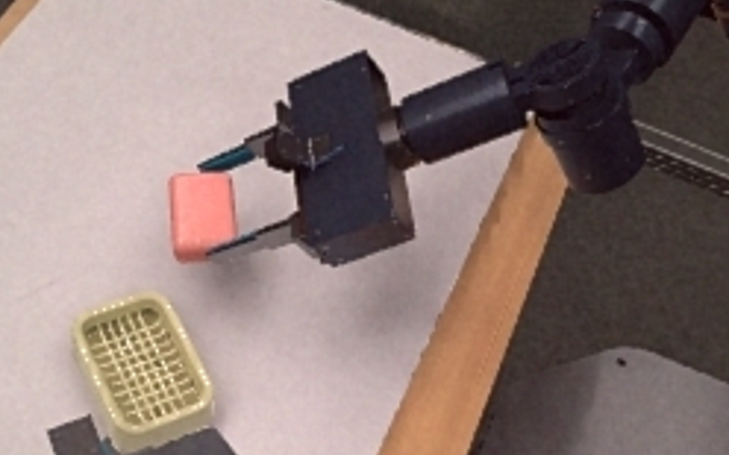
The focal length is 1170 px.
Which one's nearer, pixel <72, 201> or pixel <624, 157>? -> pixel <624, 157>
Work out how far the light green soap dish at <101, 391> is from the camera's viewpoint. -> around 91.3 cm
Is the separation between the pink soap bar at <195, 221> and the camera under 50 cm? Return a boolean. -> false
